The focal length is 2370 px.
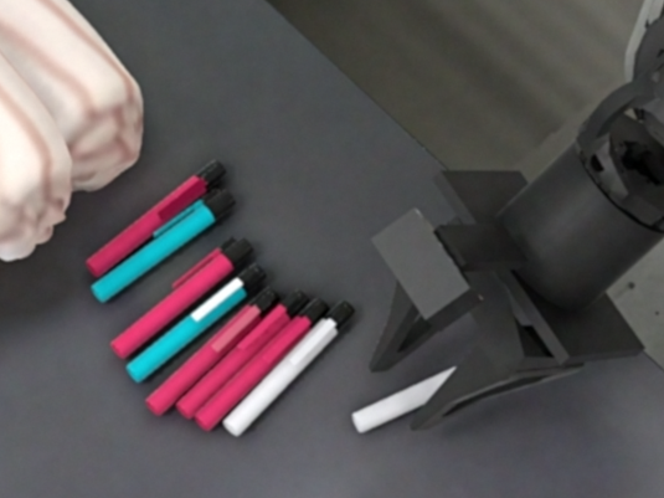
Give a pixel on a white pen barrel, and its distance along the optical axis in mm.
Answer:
[370, 412], 1100 mm

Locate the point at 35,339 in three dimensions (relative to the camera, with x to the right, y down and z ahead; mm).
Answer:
(-142, 43, 1127)

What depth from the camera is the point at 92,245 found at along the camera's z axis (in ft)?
3.77

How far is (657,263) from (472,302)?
0.60 m

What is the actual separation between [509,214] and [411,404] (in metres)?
0.12

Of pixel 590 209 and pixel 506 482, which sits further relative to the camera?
pixel 506 482

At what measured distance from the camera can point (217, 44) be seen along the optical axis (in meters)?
1.20

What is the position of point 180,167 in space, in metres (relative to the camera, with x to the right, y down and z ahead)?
(-0.075, -0.040, 1.167)

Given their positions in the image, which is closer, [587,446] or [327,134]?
[587,446]

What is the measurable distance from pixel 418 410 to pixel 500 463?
0.05m

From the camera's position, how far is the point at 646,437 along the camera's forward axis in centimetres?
110.6

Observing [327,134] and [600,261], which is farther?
[327,134]

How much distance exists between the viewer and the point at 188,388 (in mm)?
1110

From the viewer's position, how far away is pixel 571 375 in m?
1.12

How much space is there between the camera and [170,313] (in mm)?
1123

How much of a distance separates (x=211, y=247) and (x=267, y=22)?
129 millimetres

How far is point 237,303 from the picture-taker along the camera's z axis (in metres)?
1.14

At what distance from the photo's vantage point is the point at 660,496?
1.09 metres
